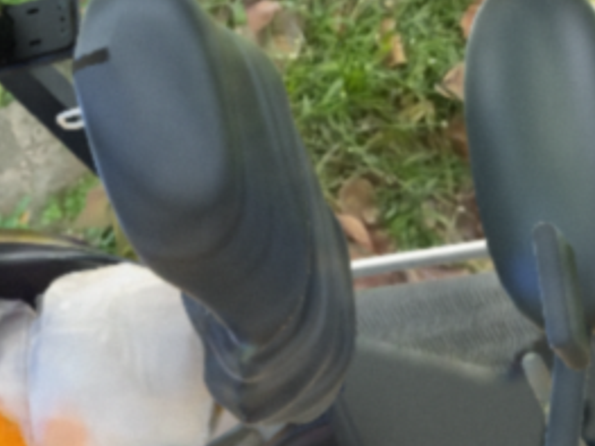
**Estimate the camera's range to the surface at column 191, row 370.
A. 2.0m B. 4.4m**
B. 4.4m

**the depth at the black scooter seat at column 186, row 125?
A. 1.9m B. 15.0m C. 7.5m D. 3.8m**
D. 3.8m

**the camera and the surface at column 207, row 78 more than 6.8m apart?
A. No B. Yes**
A. No

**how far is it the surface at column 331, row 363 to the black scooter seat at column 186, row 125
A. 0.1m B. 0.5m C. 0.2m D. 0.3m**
B. 0.5m

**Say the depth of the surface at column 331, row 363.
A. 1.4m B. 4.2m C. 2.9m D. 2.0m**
B. 4.2m

